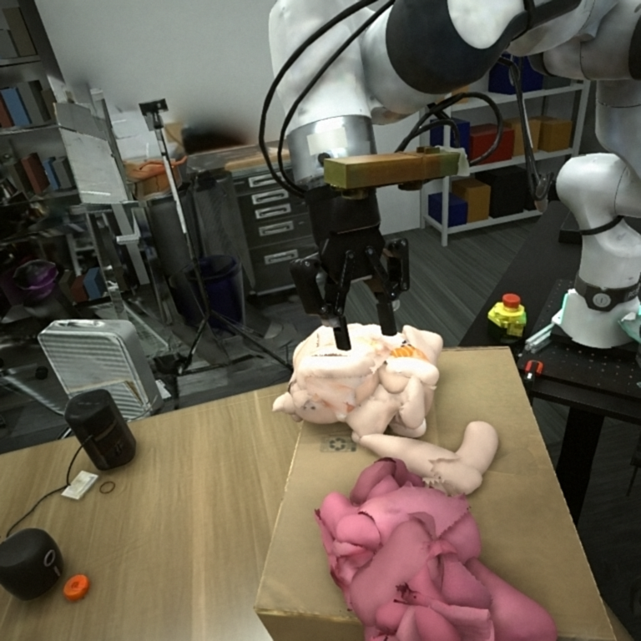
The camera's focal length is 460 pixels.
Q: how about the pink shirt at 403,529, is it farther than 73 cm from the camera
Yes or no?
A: No
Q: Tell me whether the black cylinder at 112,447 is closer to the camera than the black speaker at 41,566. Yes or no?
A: No
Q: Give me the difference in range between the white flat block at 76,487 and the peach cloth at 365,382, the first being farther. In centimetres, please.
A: 34.2 cm
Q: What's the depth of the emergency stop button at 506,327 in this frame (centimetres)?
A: 111.8 cm
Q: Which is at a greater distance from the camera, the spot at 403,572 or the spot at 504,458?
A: The spot at 504,458
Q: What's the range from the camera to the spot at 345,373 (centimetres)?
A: 62.9 cm
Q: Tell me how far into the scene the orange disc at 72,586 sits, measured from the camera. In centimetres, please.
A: 78.5 cm
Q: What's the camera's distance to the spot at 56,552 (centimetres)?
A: 79.7 cm
